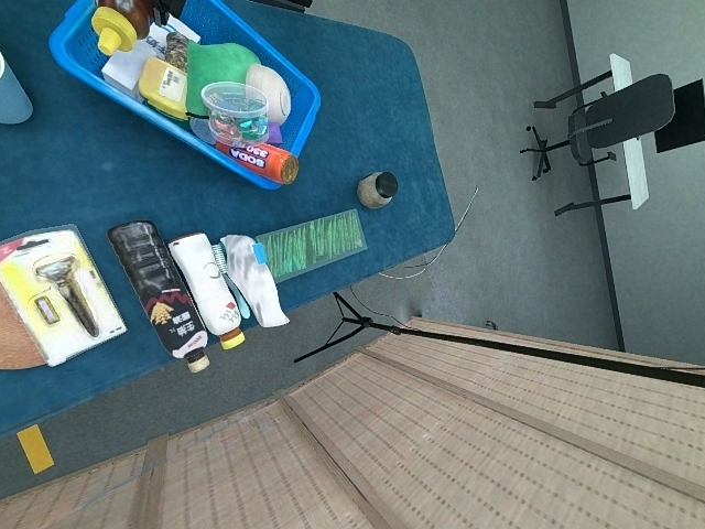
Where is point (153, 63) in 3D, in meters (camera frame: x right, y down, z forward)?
(-0.333, -0.337, 0.432)

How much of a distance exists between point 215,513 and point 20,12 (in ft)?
3.703

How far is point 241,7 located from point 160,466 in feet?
4.552

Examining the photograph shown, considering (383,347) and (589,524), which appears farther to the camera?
(383,347)

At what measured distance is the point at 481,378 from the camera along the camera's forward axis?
1.055 m

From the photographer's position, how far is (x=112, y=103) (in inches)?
17.94

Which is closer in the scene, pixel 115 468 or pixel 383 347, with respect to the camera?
pixel 115 468

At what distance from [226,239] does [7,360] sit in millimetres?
343

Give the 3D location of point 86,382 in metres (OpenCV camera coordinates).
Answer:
(-0.433, 0.191, 0.420)

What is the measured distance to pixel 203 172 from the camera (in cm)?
52.8

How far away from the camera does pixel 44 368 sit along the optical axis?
1.299 feet

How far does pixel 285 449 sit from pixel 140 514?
0.412 metres

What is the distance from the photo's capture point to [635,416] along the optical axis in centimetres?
73.3

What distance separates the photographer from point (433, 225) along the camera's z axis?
914mm

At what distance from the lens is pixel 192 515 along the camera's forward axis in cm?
71.7

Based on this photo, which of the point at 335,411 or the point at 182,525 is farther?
the point at 335,411

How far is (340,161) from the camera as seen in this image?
714mm
